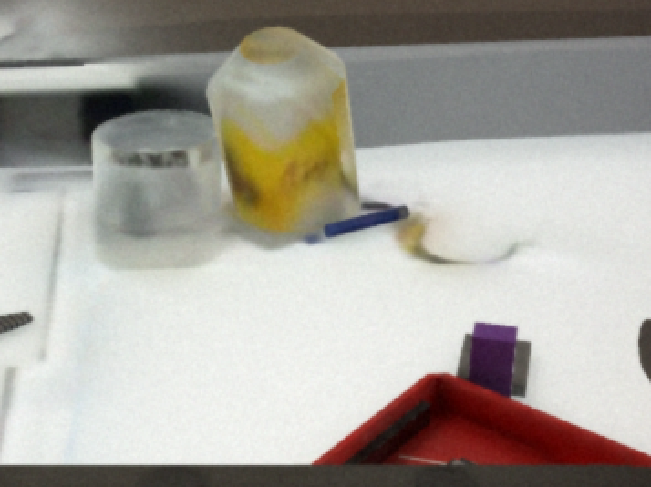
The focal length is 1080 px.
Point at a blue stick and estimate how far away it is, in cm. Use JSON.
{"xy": [376, 217], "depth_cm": 55.5}
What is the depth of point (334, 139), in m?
0.534
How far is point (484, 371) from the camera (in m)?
0.406
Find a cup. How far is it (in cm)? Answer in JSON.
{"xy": [159, 172], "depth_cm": 54.2}
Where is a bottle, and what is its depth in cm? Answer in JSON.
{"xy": [252, 113], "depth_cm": 51.4}
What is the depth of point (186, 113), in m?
0.594
